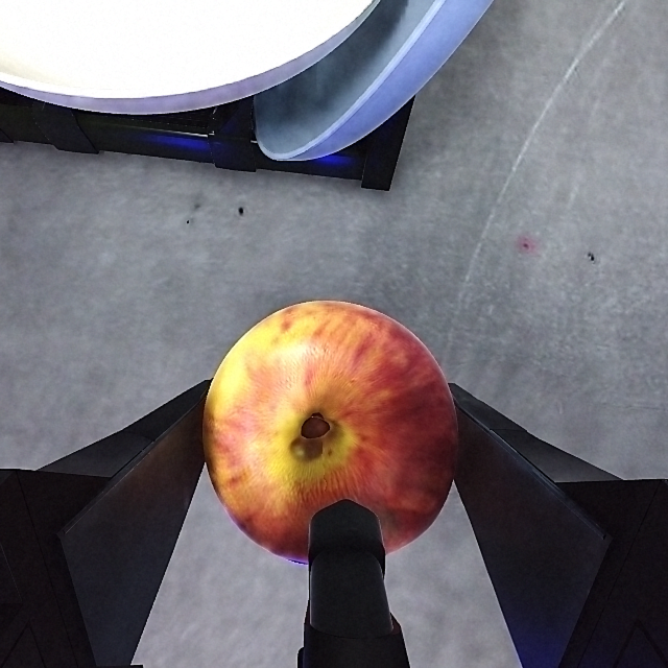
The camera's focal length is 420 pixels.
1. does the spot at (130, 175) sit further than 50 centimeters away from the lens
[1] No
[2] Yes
[1] No
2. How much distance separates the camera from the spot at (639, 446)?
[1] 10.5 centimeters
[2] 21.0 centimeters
[2] 21.0 centimeters
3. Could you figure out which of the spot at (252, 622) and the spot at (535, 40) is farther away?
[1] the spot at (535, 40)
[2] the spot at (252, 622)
[1] the spot at (535, 40)
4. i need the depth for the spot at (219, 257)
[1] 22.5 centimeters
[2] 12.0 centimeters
[1] 22.5 centimeters
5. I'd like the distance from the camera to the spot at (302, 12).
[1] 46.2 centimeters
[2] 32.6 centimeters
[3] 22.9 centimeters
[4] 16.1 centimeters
[4] 16.1 centimeters
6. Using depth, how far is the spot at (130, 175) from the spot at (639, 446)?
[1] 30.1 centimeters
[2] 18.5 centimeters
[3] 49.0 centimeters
[1] 30.1 centimeters
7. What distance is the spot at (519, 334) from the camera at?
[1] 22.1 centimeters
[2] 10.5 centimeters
[1] 22.1 centimeters
